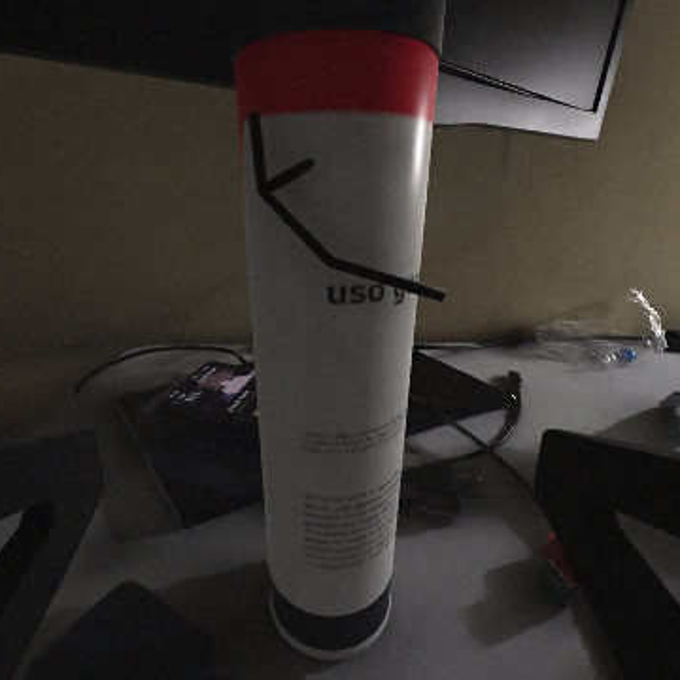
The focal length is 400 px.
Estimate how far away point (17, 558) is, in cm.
6.3
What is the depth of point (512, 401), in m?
0.328
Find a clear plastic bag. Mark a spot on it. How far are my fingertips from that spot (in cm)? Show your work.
Where the fingertips would meet: pixel (319, 459), depth: about 8.1 cm
Clear plastic bag: pixel (620, 337), depth: about 41.6 cm
Ahead = object depth - fingertip depth = 41.6 - 8.1 = 33.5 cm
Right of the fingertips: about 31.3 cm
Down from the fingertips: about -2.7 cm
Distance = sqrt(ahead^2 + right^2 + down^2) = sqrt(33.5^2 + 31.3^2 + (-2.7)^2) = 45.9 cm
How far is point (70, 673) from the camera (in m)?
0.125
